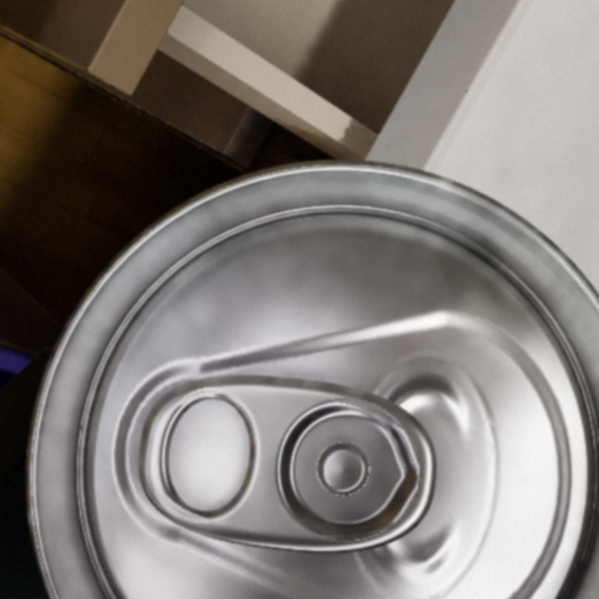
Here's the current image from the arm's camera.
Can you estimate how far the can near (277, 535) is from pixel (374, 409)?

1.3 cm

Could you estimate how far pixel (73, 260) is from the camera?

126.5 cm

How much is the distance from pixel (68, 447) to pixel (217, 498)?

1.4 cm

Please report the distance between the lens and the can near (277, 535).

8.7 cm

Is pixel (479, 230) in excess of 4.1 cm from the lens?

yep

